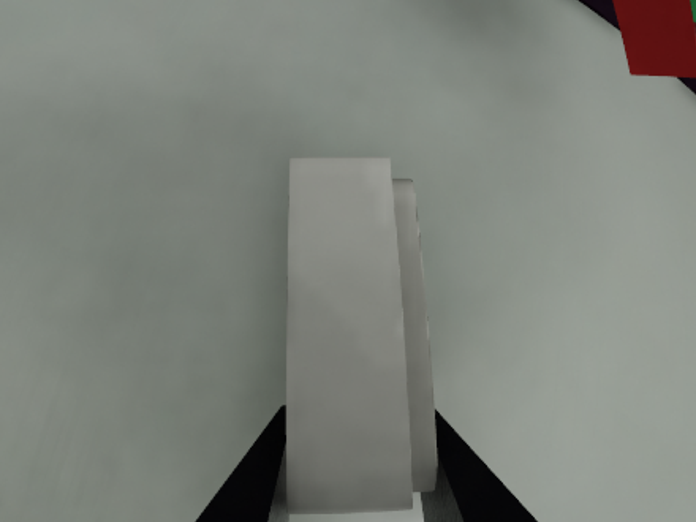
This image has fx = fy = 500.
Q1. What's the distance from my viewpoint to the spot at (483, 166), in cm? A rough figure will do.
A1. Around 18 centimeters

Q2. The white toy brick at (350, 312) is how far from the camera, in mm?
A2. Around 82 millimeters

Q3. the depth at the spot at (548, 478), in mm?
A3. Around 164 millimeters

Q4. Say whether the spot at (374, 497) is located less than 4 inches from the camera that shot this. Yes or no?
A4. Yes

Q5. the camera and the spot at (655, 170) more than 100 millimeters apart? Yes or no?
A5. Yes

